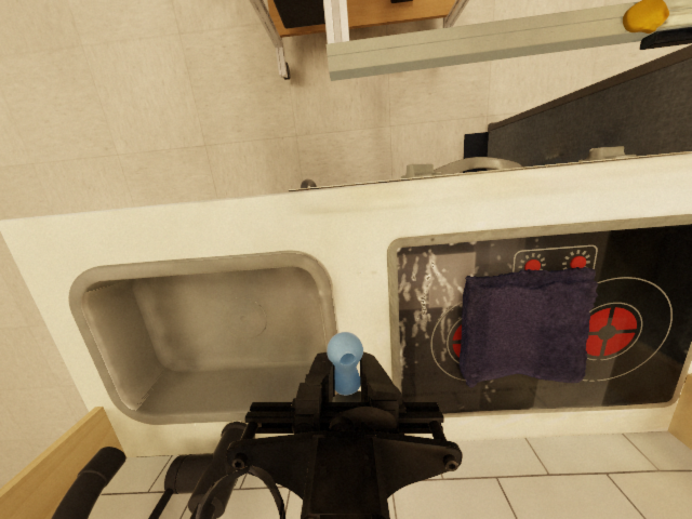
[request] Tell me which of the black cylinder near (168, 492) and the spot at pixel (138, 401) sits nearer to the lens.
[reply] the black cylinder near (168, 492)
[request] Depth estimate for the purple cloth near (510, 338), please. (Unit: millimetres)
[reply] 211 mm
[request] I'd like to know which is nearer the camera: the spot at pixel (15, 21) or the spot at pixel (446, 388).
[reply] the spot at pixel (446, 388)
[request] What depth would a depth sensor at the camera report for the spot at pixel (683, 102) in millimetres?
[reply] 349 mm
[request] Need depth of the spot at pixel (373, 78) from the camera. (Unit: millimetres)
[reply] 755 mm
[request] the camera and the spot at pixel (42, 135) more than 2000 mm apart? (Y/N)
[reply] N
